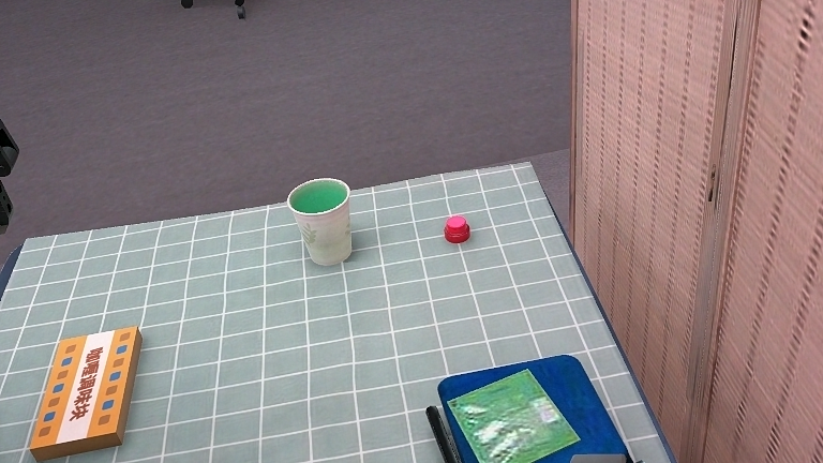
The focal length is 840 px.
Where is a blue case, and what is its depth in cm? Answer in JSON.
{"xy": [568, 378], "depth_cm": 75.9}
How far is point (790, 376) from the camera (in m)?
0.65
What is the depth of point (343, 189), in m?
0.99
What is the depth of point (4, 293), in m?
1.04
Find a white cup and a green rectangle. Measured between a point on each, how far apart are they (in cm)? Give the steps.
White cup: at (323, 210), depth ≈ 102.2 cm
Green rectangle: at (490, 417), depth ≈ 73.2 cm
Difference in the image plane ≈ 25.8 cm
Depth difference = 102.2 - 73.2 = 29.0 cm
Distance = sqrt(difference in the image plane^2 + depth difference^2) = sqrt(25.8^2 + 29.0^2) = 38.8 cm
